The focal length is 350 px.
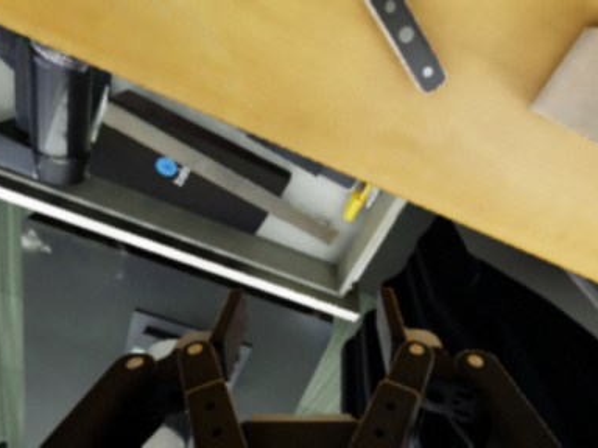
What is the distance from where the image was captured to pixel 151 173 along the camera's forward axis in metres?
0.432

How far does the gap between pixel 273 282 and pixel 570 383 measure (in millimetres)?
588

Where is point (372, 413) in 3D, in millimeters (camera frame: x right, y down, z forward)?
(20, 52, 95)

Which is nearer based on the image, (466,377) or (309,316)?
(466,377)

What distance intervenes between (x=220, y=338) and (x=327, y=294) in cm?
34.6

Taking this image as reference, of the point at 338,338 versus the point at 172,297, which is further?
the point at 338,338

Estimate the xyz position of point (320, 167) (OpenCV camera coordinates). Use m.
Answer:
(0.026, -0.068, 0.421)

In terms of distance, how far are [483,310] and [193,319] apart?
719 millimetres

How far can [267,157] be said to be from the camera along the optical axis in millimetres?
447

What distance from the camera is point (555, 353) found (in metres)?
0.651

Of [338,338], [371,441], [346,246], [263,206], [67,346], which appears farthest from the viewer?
[338,338]

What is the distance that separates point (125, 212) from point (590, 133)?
456 mm

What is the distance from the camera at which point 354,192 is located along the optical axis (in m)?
0.446

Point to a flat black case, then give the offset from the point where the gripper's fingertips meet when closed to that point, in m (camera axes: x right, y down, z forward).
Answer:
(161, 109), offset (-0.163, -0.168, 0.239)

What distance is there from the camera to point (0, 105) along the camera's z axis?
45.1 centimetres

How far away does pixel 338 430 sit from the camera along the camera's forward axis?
0.098 m

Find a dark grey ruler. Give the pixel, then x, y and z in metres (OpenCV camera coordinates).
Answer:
(139, 133), at (-0.175, -0.101, 0.404)

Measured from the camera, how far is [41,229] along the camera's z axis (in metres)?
0.583

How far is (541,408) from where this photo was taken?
63.5 centimetres
